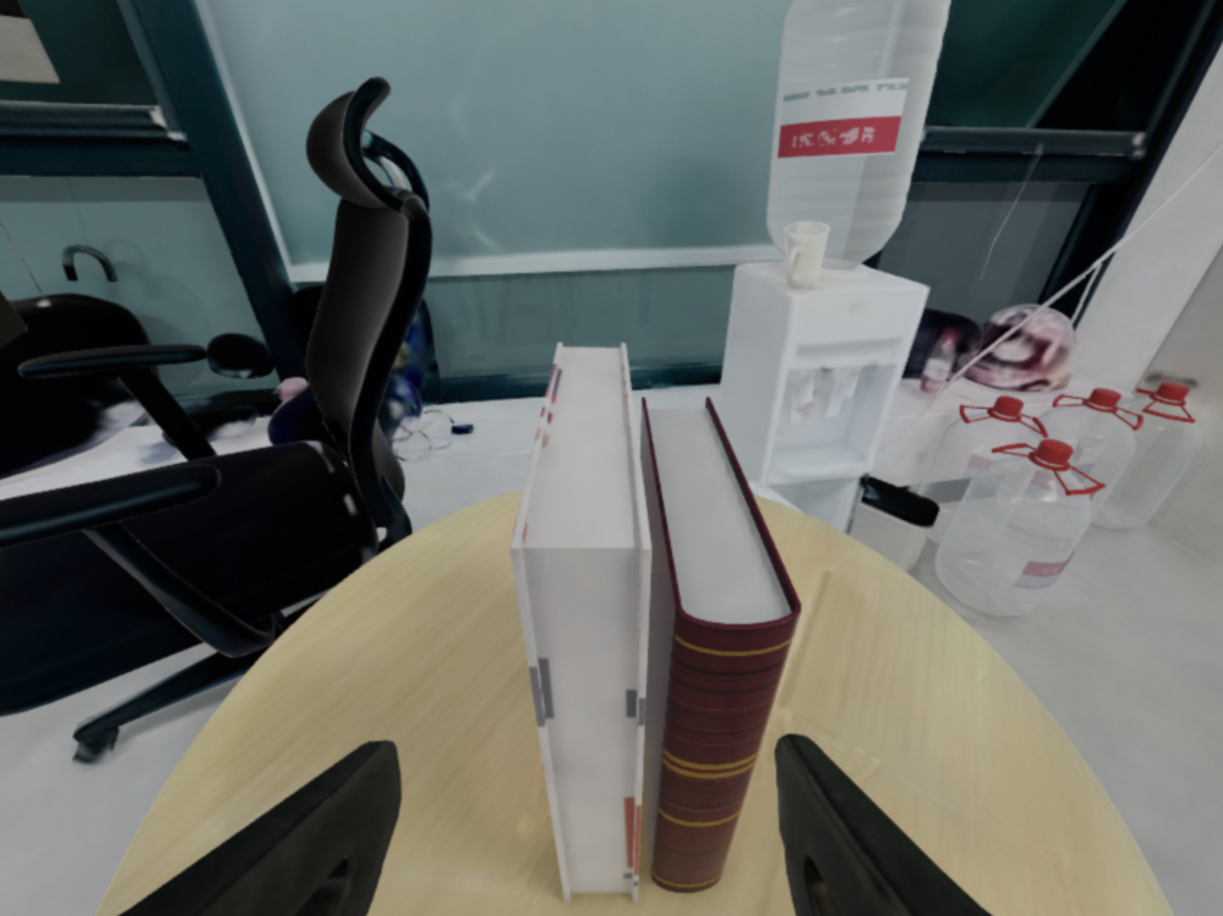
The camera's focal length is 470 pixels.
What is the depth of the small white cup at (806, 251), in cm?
89.1
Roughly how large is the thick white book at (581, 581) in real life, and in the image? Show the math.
True size ≈ 28.7 cm
Edges: (581, 347), (581, 892)
Size in the image = 892 − 347 = 545 px
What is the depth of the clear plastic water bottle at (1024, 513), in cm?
118.8
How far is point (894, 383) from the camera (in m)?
1.05
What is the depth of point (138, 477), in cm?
57.3
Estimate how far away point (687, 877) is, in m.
0.25
